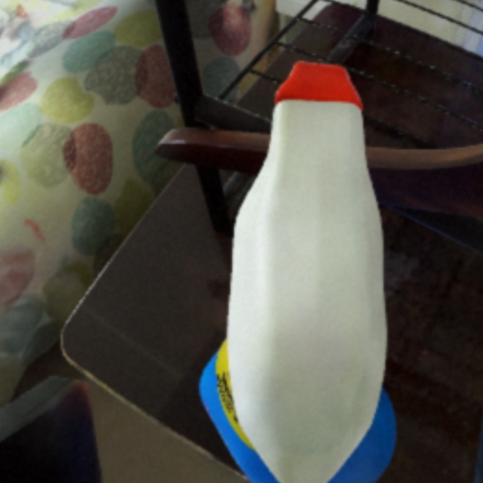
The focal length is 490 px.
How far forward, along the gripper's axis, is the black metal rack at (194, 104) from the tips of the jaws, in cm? approximately 18.2 cm
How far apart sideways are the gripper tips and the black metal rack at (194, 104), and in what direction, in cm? 5.7 cm to the left
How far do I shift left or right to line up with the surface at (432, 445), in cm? 9.5 cm to the right
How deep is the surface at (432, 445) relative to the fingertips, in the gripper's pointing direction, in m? approximately 0.231 m
